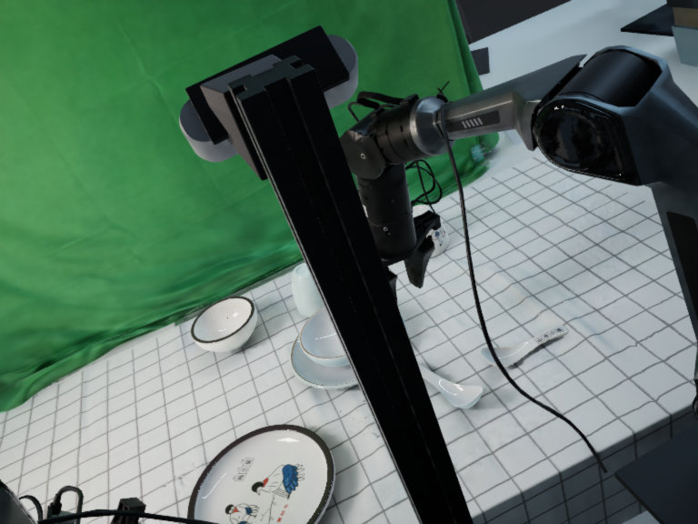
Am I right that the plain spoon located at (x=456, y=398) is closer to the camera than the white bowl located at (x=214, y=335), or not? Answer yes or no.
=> yes
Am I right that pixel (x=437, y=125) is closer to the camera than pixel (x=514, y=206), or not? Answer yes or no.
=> yes
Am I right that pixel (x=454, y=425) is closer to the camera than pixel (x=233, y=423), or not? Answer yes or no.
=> yes
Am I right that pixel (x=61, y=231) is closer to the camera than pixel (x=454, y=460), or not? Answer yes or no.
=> no
